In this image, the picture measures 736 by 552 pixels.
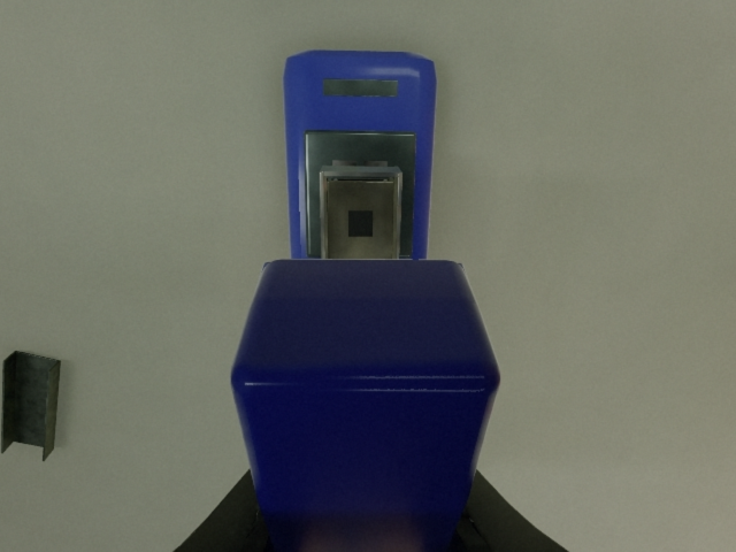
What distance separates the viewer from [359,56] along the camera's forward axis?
103 millimetres

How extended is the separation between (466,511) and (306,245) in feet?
0.22

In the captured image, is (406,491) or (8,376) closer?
(406,491)

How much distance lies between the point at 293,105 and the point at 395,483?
85 mm

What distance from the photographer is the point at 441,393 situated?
0.04 m

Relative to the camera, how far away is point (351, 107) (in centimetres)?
10.5

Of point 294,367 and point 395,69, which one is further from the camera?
point 395,69

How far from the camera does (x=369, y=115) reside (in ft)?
0.35

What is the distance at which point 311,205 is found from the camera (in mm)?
109

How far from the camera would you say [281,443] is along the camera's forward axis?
0.04 meters

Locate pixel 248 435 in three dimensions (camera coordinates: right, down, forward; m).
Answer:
(-0.010, 0.013, 0.040)

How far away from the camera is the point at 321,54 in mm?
103

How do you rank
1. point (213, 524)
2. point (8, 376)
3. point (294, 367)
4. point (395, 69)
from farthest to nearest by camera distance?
1. point (8, 376)
2. point (395, 69)
3. point (213, 524)
4. point (294, 367)

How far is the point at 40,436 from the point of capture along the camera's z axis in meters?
0.15

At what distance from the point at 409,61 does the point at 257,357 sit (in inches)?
3.39

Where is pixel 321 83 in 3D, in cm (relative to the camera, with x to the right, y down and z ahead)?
(-1.0, -4.1, 10.4)
